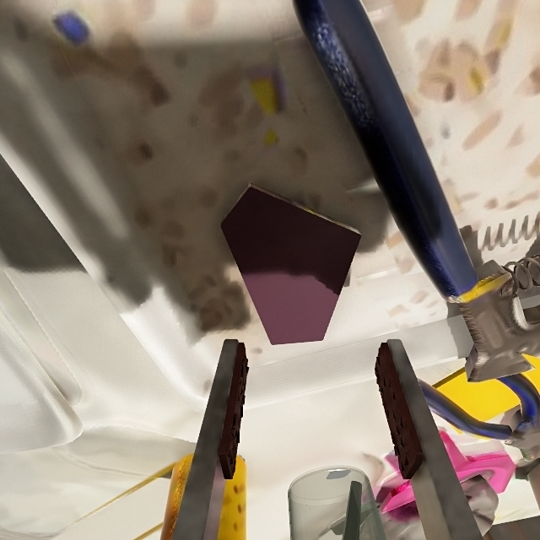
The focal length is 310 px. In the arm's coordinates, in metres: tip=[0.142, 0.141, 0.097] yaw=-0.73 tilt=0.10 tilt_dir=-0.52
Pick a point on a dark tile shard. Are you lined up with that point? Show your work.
Dark tile shard: at (269, 244)
Where the gripper would land: (301, 303)
Offset right in the picture ≈ -0.014 m
Offset up in the picture ≈ 0.033 m
Picture right, in the arm's axes = (cos(yaw), sin(yaw)) = (cos(-0.73), sin(-0.73)) = (0.745, -0.667)
Picture up, in the arm's axes = (-sin(yaw), cos(yaw)) = (0.667, 0.745)
Move = offset right × picture right + offset up × picture up = -0.014 × (0.745, -0.667) + 0.033 × (0.667, 0.745) = (0.012, 0.034) m
Target = tip + move = (0.142, 0.141) + (0.012, 0.034) = (0.154, 0.175) m
Length of the move = √(0.012² + 0.034²) = 0.036 m
Lined up (within 0.02 m)? 0.036 ≥ 0.02, so no
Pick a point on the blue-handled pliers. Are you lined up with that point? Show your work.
Blue-handled pliers: at (535, 426)
Where the gripper would land: (301, 303)
Offset right in the picture ≈ 0.179 m
Offset up in the picture ≈ -0.132 m
Picture right, in the arm's axes = (cos(yaw), sin(yaw)) = (cos(-0.73), sin(-0.73)) = (0.745, -0.667)
Picture up, in the arm's axes = (-sin(yaw), cos(yaw)) = (0.667, 0.745)
Move = offset right × picture right + offset up × picture up = 0.179 × (0.745, -0.667) + (-0.132) × (0.667, 0.745) = (0.045, -0.218) m
Target = tip + move = (0.142, 0.141) + (0.045, -0.218) = (0.187, -0.077) m
Length of the move = √(0.045² + (-0.218)²) = 0.223 m
Lined up (within 0.02 m)? 0.223 ≥ 0.02, so no
